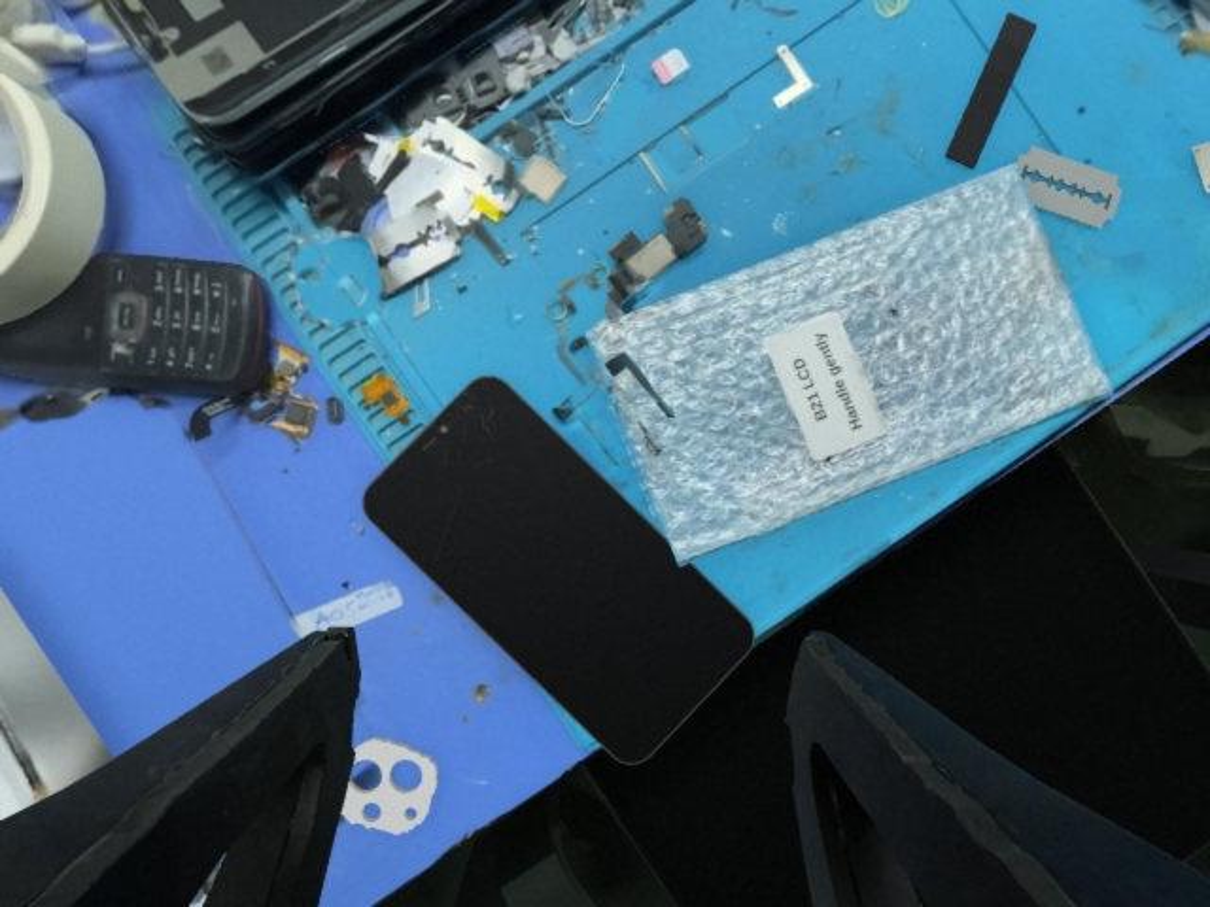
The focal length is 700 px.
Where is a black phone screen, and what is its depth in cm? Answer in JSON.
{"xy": [486, 524], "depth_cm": 25.8}
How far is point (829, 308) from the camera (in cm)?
25.9
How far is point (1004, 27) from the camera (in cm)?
26.5
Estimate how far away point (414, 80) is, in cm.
25.7
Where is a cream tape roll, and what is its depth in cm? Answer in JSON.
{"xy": [63, 212], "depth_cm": 23.5}
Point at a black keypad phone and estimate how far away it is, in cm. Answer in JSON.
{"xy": [142, 310], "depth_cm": 25.0}
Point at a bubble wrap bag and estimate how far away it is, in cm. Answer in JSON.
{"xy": [766, 363], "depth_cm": 25.9}
